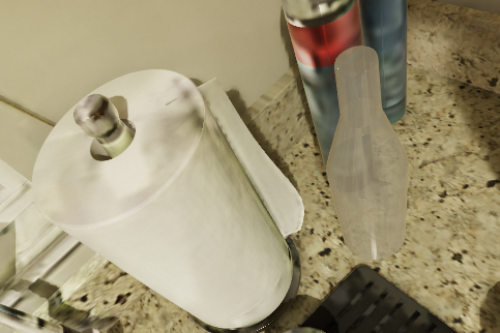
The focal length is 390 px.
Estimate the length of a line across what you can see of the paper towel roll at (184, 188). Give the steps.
Physical size: about 16.8 cm
Endpoints: (128, 274), (236, 110)
Size in pixels = sqrt((236 - 128)^2 + (274 - 110)^2) = 196 px
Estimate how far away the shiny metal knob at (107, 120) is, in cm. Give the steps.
Physical size: about 2.7 cm
Endpoints: (92, 136), (117, 111)
Size in pixels = sqrt((117 - 92)^2 + (136 - 111)^2) = 35 px
Depth = focal length * physical size / size in pixels = 390 * 2.7 / 35 = 30.1 cm
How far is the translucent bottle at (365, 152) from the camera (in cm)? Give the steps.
Physical size: about 6.8 cm
Endpoints: (329, 152), (405, 152)
Size in pixels = 405 - 329 = 76 px
Depth = focal length * physical size / size in pixels = 390 * 6.8 / 76 = 34.9 cm
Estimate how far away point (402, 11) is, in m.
0.440
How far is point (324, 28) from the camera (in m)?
0.336
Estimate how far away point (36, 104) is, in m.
0.370
